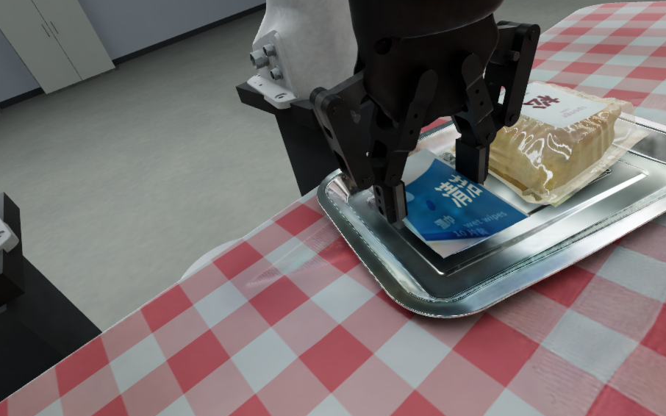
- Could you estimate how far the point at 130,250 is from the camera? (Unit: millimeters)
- About 1595 millimetres from the camera.
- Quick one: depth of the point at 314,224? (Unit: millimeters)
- 303 millimetres from the camera.
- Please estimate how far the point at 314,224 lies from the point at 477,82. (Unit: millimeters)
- I'd say 159 millimetres.
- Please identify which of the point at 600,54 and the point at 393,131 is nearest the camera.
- the point at 393,131
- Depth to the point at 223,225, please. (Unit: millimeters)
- Its depth is about 1595 millimetres.
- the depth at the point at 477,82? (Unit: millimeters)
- It's roughly 206 millimetres from the lens.
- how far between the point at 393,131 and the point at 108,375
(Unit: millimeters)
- ~233 millimetres
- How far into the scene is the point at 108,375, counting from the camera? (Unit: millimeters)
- Close to 227 millimetres.
